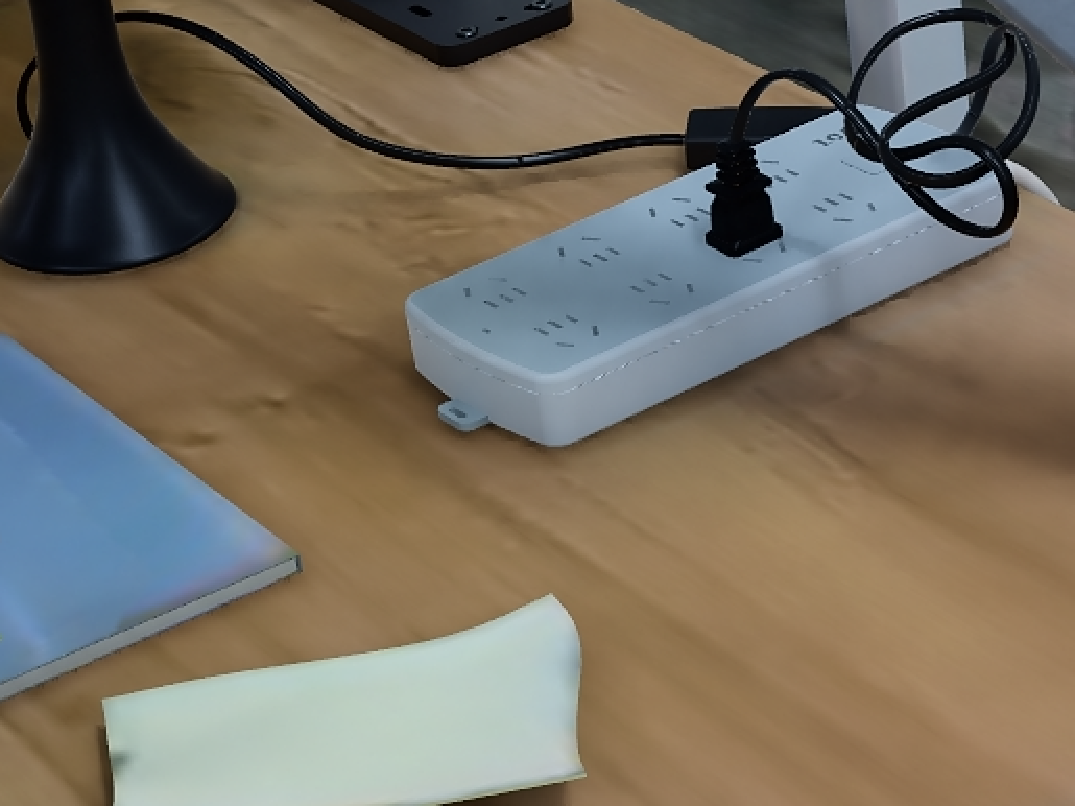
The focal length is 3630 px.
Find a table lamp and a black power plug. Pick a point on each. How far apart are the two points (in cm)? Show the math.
Table lamp: at (82, 197), depth: about 143.4 cm
Black power plug: at (739, 193), depth: about 129.9 cm
Gap across the image: about 24.7 cm
Depth gap = 143.4 - 129.9 = 13.5 cm
Total distance = sqrt(gap across the image^2 + depth gap^2) = sqrt(24.7^2 + 13.5^2) = 28.1 cm
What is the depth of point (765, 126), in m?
1.432
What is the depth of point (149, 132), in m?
1.446
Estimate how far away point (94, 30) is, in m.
1.421
